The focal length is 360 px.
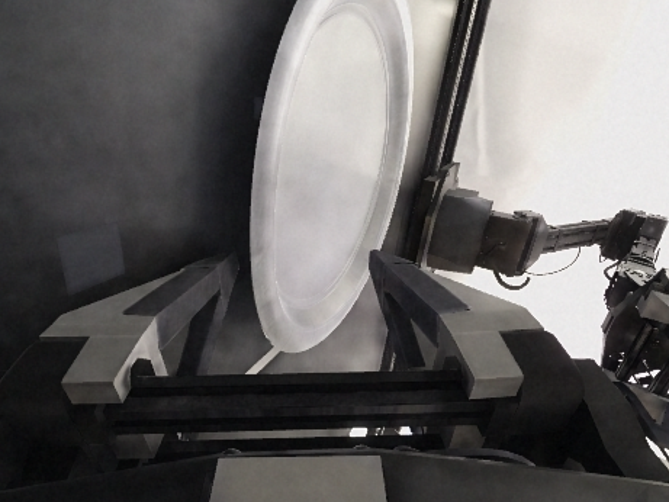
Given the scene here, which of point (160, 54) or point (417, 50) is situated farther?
point (417, 50)

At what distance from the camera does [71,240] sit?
0.104 m

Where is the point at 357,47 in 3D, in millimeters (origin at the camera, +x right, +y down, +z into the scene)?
(15, -135, 241)

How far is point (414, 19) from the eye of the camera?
0.335 meters

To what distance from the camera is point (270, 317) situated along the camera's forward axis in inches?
7.44

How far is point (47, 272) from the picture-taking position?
0.330 feet

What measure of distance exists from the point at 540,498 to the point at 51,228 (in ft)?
0.420

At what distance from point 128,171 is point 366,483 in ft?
0.367

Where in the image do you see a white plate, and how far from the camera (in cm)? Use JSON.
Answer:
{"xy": [325, 128], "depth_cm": 23.0}

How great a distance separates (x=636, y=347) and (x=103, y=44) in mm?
454

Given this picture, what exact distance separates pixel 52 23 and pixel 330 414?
0.116 meters

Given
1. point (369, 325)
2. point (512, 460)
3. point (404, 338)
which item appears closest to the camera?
point (512, 460)

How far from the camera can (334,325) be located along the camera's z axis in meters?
0.304

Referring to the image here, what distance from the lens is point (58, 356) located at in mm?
81

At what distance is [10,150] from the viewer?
0.282 feet

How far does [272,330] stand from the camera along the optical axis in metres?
0.197

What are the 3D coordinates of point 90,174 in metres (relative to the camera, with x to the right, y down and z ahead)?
(-0.072, -0.022, 0.105)

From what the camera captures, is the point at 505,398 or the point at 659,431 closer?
the point at 505,398
